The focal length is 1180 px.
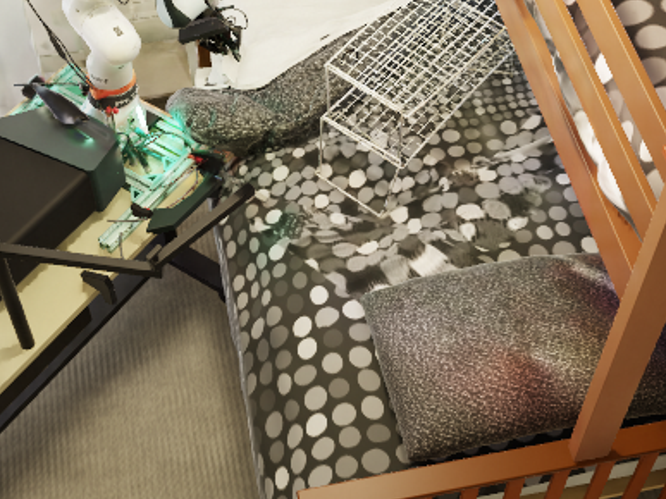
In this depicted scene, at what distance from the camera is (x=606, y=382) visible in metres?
2.155

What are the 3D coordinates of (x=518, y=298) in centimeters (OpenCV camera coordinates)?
(41.0, 10.8, 257.9)

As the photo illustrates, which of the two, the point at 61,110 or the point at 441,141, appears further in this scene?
the point at 441,141

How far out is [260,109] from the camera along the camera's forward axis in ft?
10.228

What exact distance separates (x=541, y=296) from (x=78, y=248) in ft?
3.778

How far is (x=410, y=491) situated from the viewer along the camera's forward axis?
237.7 centimetres

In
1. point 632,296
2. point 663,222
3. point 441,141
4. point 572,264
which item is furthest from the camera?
point 441,141

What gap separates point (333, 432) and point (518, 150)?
960mm

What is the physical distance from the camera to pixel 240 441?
3402 mm

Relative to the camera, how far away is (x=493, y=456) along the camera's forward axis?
2424 mm

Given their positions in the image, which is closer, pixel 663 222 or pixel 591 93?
pixel 663 222

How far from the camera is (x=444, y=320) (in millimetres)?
2574

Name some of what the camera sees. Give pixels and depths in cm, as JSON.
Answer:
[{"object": "white bedsheet", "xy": [281, 47], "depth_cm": 327.6}]

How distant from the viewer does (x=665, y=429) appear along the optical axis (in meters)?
2.464

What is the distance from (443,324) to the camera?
8.431ft

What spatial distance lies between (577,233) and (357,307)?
23.70 inches

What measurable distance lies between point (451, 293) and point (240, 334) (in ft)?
2.017

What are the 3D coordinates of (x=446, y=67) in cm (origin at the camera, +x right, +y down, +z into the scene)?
(32.0, -51.1, 329.4)
